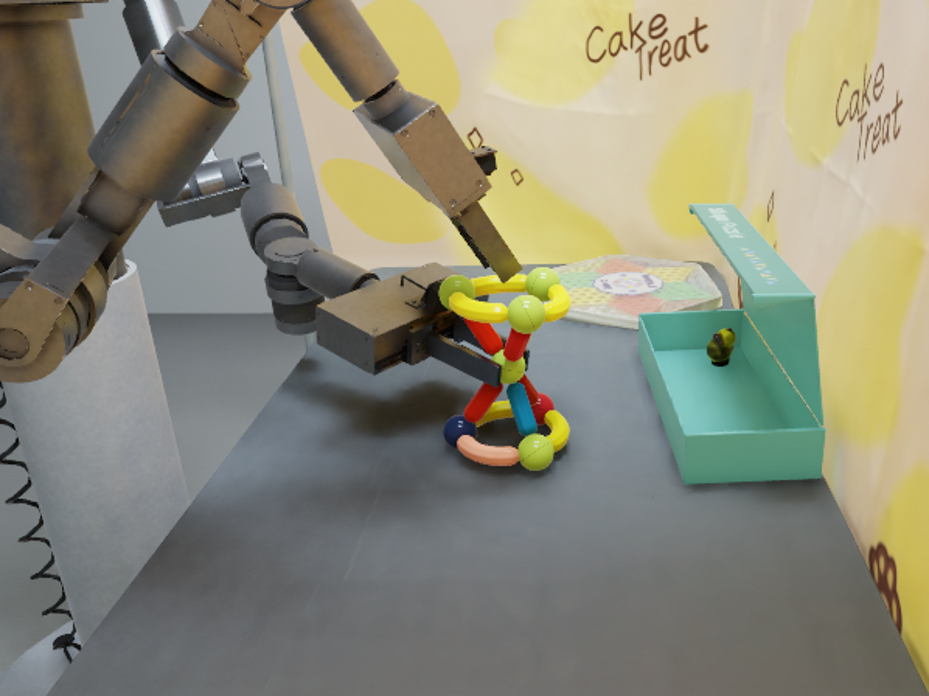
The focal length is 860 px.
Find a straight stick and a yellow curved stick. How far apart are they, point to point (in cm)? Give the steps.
Straight stick: at (519, 403), depth ≈ 81.1 cm
Yellow curved stick: at (463, 302), depth ≈ 76.3 cm
Difference across the image ≈ 10.5 cm
Depth difference = 81.1 - 76.3 = 4.8 cm
Straight-line distance = √(difference across the image² + depth difference²) = √(10.5² + 4.8²) = 11.5 cm
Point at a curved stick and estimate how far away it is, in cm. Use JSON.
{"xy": [511, 455], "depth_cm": 79.9}
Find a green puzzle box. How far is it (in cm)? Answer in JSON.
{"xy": [743, 401], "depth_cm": 93.4}
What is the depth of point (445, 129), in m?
0.679
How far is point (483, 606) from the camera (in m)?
0.637
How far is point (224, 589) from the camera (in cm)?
66.1
